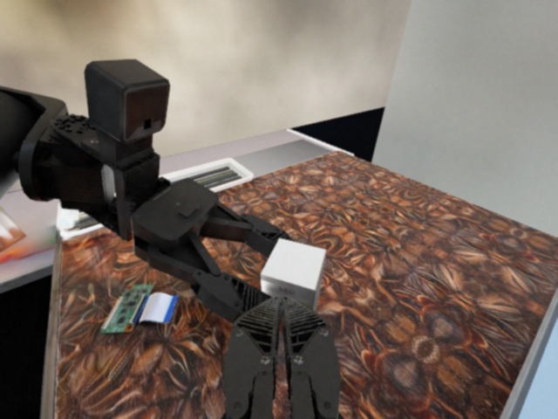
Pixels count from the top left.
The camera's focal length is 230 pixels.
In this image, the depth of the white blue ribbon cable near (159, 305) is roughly 264 millimetres.
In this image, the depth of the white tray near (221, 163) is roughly 582 millimetres.
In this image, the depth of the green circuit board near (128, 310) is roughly 265 millimetres.
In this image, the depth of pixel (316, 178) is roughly 527 millimetres.
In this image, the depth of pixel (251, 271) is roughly 315 millimetres.
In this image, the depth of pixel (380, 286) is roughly 294 millimetres.
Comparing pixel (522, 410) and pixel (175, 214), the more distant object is pixel (175, 214).
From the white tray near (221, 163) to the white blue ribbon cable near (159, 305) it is 388 millimetres.
